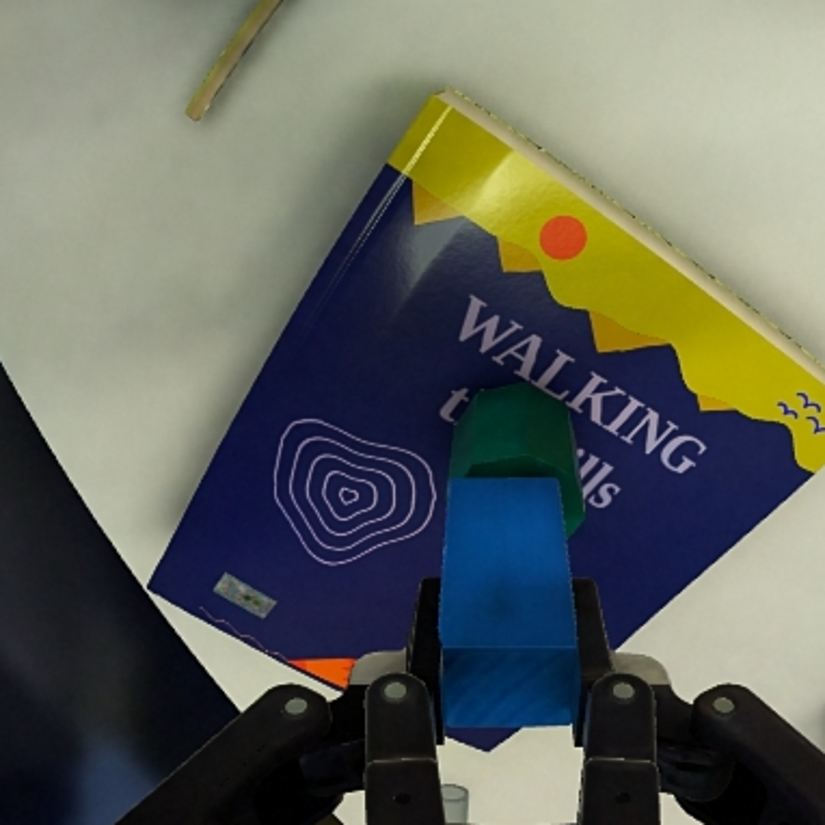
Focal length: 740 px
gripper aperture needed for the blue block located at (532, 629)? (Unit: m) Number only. 0.029
